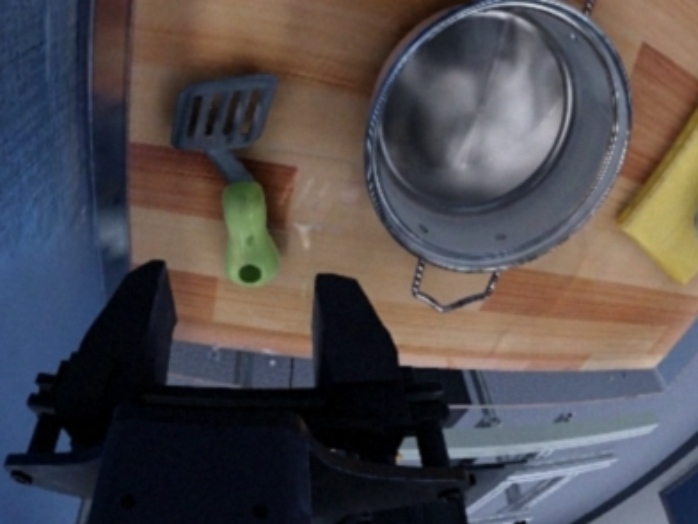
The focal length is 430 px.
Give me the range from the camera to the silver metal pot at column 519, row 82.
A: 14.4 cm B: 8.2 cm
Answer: A
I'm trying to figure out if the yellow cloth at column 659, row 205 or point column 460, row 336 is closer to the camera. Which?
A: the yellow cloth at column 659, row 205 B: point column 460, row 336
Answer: A
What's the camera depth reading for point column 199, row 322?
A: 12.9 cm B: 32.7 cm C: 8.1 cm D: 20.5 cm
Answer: D
